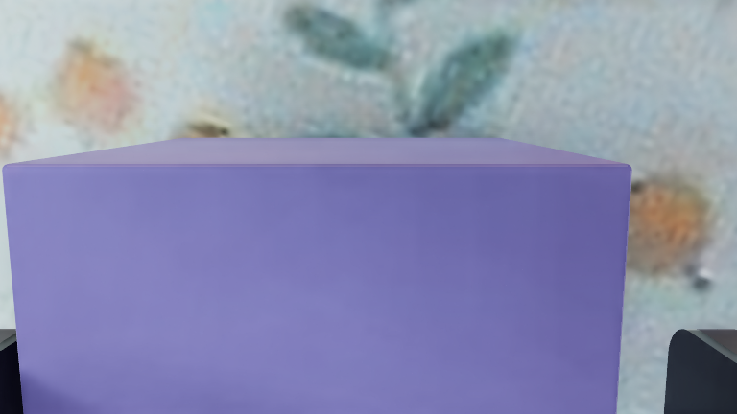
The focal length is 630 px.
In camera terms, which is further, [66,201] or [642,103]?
[642,103]

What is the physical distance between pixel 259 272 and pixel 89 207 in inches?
0.81

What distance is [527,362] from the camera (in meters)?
0.074

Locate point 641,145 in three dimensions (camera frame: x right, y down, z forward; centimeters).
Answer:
(6.0, -1.4, 13.9)

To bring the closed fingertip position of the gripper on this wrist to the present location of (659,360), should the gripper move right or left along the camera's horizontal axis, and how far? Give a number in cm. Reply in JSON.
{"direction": "right", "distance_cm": 6.9}

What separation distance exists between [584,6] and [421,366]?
0.313 ft

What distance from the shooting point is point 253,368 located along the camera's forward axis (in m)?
0.074

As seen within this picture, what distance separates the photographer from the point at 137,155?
8.3 centimetres

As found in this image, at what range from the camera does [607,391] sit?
75 mm

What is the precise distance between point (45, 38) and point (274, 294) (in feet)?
0.322

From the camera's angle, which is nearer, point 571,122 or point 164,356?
point 164,356

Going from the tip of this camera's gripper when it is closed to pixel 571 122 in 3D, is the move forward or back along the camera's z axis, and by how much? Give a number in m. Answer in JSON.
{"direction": "forward", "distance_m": 0.045}

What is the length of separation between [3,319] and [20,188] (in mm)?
92

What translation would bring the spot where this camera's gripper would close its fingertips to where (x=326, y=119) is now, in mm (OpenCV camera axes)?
(-8, -45, 45)

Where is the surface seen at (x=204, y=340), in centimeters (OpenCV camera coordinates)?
(-1.9, 1.6, 7.3)

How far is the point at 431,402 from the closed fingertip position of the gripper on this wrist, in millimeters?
21

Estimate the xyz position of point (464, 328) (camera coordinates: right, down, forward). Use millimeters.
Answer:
(11, 14, 73)

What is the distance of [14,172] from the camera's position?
0.070 m

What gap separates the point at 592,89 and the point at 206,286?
0.100 metres

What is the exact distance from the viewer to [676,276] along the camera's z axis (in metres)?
0.144

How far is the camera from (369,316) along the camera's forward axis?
73mm

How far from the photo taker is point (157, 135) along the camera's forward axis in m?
0.139

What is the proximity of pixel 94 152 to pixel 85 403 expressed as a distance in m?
0.035

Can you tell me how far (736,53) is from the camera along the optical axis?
136mm

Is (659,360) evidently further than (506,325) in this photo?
Yes
